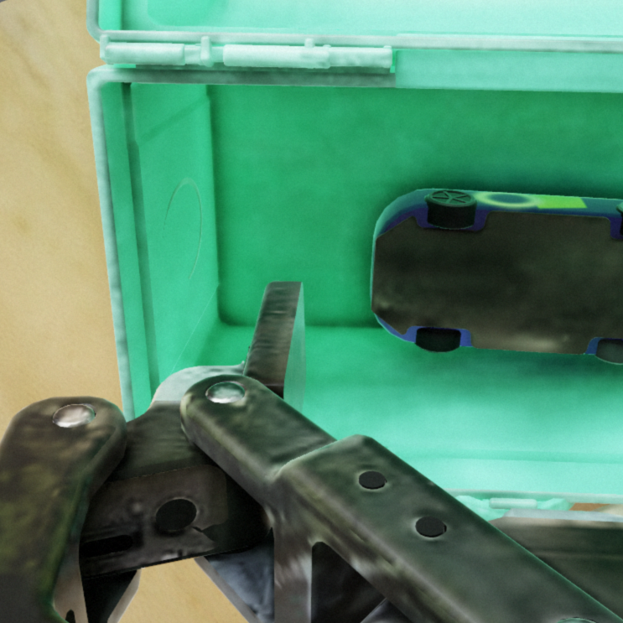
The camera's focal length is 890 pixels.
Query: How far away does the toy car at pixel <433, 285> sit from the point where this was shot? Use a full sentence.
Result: In this image, the depth of the toy car at pixel <433, 285> is roughly 18.2 cm.
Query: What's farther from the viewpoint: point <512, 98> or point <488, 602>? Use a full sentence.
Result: Measured from the camera, the farther of point <512, 98> and point <488, 602> is point <512, 98>.
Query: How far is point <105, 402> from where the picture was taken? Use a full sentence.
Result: The distance between the camera and point <105, 402> comes out to 11.4 cm.
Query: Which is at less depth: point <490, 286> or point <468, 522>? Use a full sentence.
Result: In the depth comparison of point <490, 286> and point <468, 522>, the closer one is point <468, 522>.
